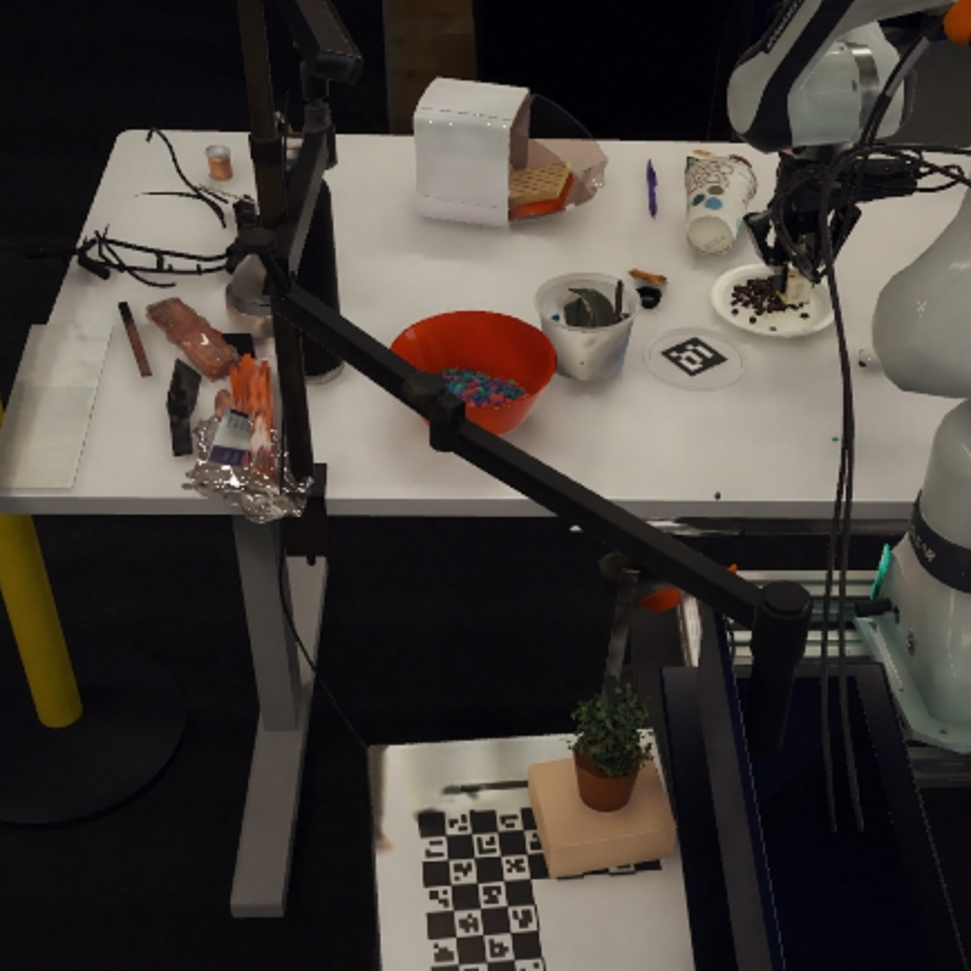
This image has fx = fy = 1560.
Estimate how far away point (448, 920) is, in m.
1.189
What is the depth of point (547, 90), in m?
3.365
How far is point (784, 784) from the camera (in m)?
1.168
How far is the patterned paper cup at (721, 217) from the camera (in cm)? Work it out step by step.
Actual span ≈ 12.7 cm
Edge pixels: (721, 156), (721, 254)
Span in pixels = 254 - 156 = 98 px
Depth = focal length * actual span / span in pixels = 1560 * 12.7 / 98 = 202.2 cm
